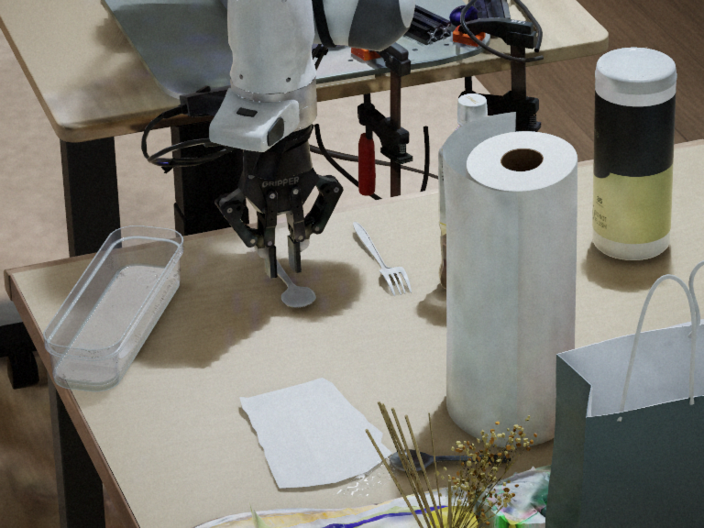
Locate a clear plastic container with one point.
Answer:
[82, 325]

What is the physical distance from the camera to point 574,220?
8.520ft

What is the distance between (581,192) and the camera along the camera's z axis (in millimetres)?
3109

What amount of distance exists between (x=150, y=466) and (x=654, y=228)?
0.637 metres

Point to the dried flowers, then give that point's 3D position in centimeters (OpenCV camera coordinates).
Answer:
(484, 466), at (11.0, 16.8, 231.7)

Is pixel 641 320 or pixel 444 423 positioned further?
pixel 444 423

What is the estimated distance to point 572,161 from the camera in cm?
257.8

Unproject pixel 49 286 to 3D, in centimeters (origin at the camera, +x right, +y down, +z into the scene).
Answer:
(-32.0, 2.4, 295.4)

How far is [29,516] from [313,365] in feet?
3.958

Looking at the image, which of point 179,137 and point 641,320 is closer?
point 641,320

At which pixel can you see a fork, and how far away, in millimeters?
(385,269), 2966 millimeters

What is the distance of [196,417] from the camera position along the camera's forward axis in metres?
2.727

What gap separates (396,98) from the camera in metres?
3.263

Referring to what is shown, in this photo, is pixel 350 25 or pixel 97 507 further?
pixel 97 507

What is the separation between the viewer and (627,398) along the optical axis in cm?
236.8

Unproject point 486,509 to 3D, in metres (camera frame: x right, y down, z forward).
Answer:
(0.120, 0.220, 2.496)

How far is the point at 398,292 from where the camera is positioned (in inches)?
115.25

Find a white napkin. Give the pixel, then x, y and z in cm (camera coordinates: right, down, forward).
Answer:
(323,434), at (-2.8, 16.5, 269.2)

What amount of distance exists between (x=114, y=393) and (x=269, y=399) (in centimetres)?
15.6

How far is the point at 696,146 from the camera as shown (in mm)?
3201

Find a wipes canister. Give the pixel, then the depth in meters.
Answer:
(643, 132), 2.894 meters

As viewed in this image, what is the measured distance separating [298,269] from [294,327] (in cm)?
8.6
